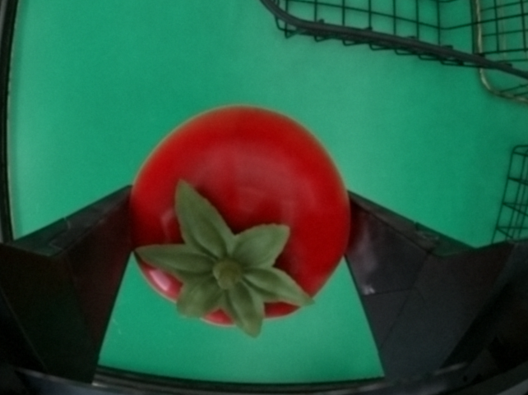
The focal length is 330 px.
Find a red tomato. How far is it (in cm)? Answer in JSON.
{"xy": [247, 181], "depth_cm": 7.5}
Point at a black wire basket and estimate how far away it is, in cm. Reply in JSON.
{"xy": [405, 45], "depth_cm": 14.1}
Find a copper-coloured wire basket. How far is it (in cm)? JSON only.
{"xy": [519, 99], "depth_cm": 25.3}
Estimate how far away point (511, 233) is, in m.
0.283
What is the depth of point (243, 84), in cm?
26.6
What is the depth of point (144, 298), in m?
0.301
